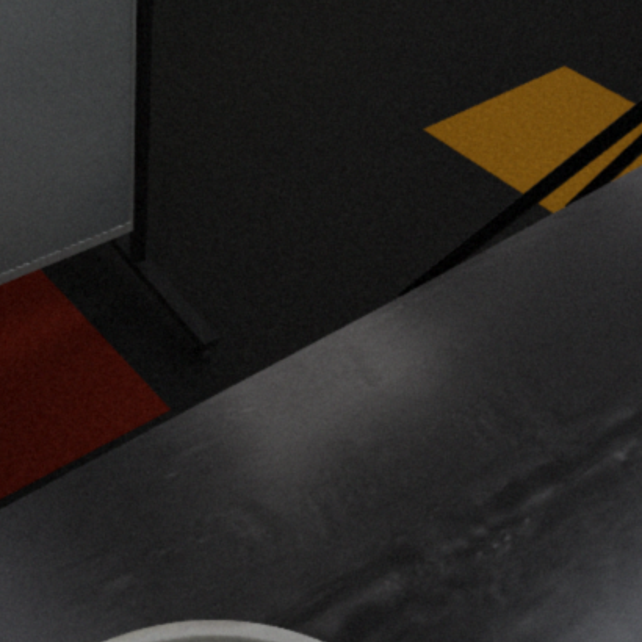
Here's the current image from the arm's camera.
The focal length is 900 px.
How much further from the lens than the point at 306,370 is the point at 556,271? Round it. 10 cm
The point at 306,370 to the point at 213,359, how far? Round it. 138 cm
What depth does the camera see the point at 213,359 at? Round it. 194 cm
